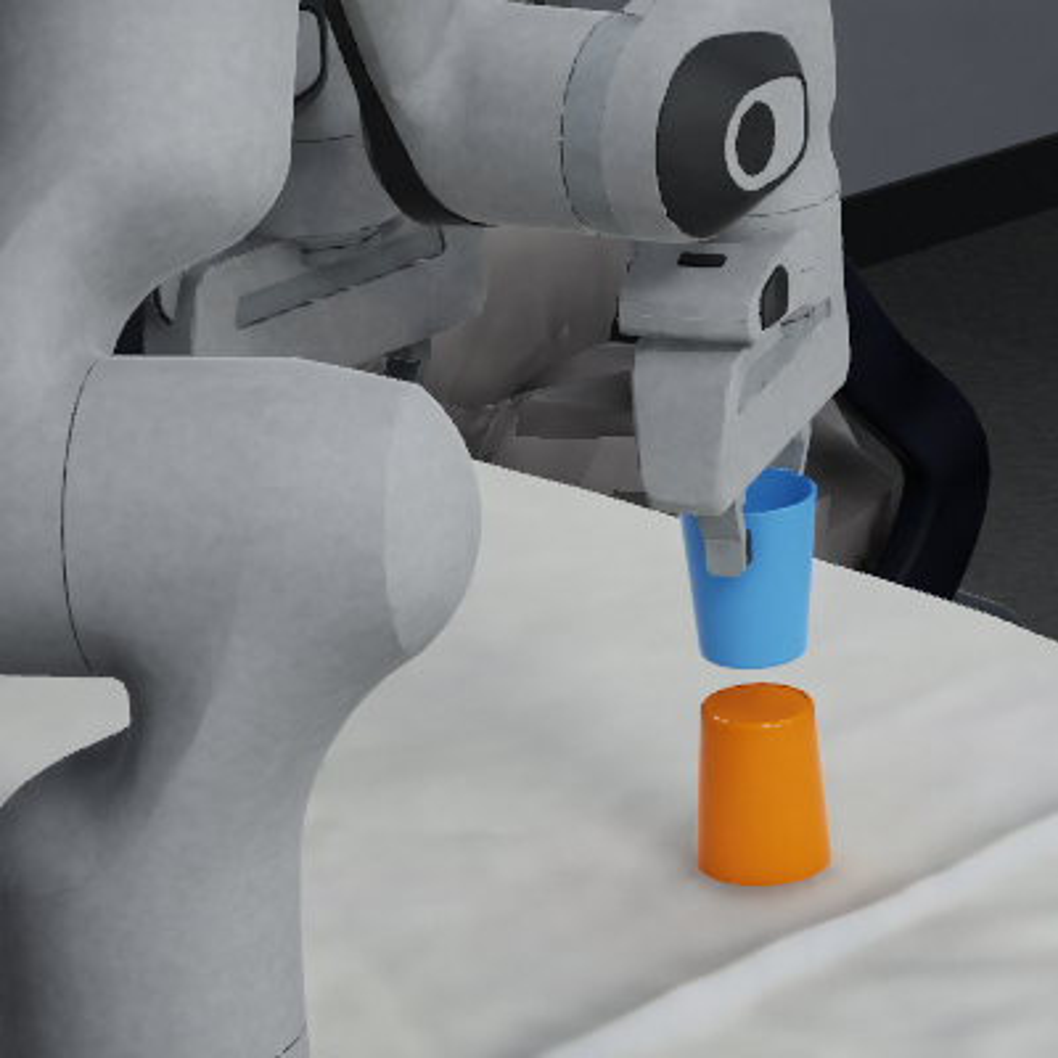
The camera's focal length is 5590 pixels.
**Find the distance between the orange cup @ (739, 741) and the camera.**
About 2.55 m.

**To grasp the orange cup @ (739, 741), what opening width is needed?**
About 0.06 m.

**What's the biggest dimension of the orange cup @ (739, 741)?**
About 0.10 m.

